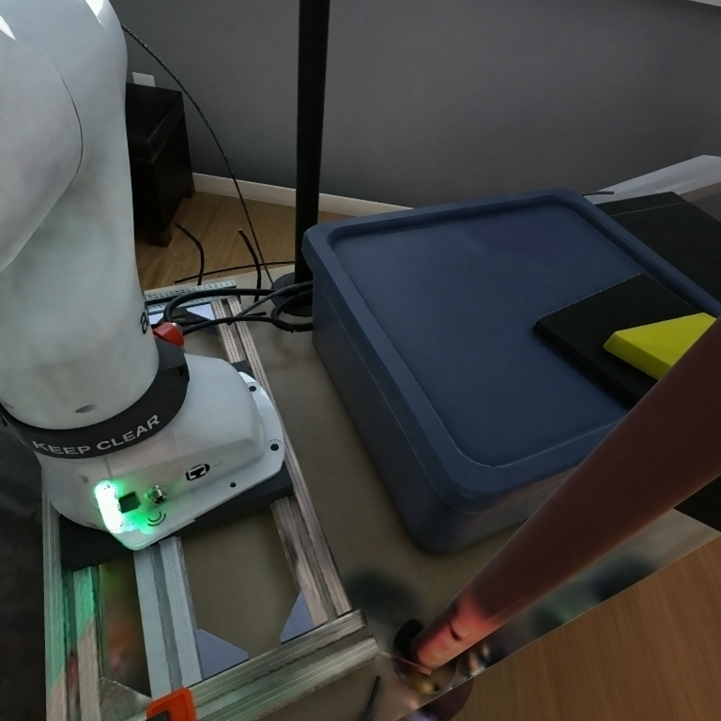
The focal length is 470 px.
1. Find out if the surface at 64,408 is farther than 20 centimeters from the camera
Yep
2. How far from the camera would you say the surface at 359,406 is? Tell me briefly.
Maybe 54.6 centimeters.
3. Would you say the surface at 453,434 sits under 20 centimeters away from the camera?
Nope
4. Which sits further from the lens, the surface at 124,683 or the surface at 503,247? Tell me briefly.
the surface at 503,247
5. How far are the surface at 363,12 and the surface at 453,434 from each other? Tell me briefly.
roughly 181.0 centimeters
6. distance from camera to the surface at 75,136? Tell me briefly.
The depth is 22.2 centimeters.
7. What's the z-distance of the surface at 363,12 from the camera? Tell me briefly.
Looks like 167.3 centimeters.
